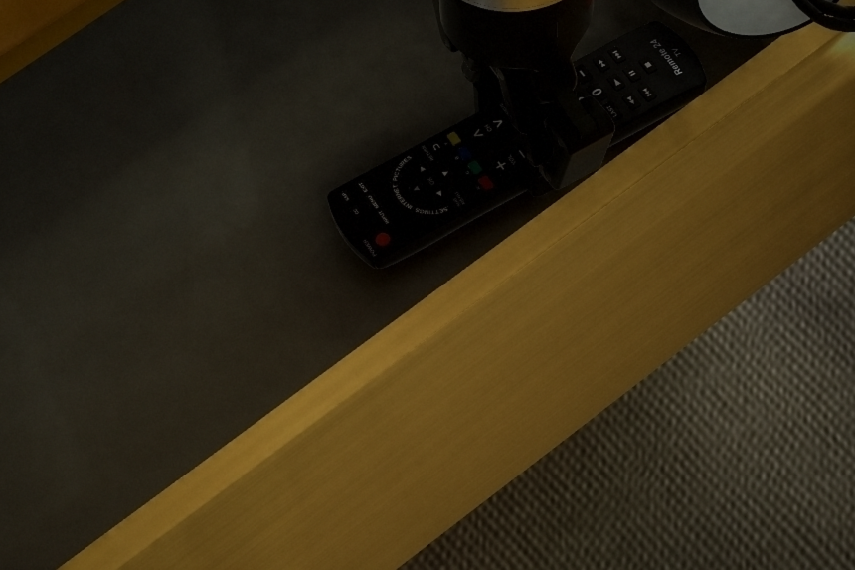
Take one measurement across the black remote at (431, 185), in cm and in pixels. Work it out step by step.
Physical span: about 5.1 cm
Opposite edges: (411, 147), (455, 229)
Apparent span = sqrt((455 - 411)^2 + (229 - 147)^2) = 93 px
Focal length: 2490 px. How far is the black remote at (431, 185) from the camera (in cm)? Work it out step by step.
Distance = focal length * physical span / apparent span = 2490 * 5.1 / 93 = 136.5 cm
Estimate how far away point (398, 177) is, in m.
1.298
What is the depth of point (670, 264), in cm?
122.4
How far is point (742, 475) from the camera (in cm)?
157.3
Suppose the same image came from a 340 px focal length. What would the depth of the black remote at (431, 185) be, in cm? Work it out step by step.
Distance = focal length * physical span / apparent span = 340 * 5.1 / 93 = 18.6 cm
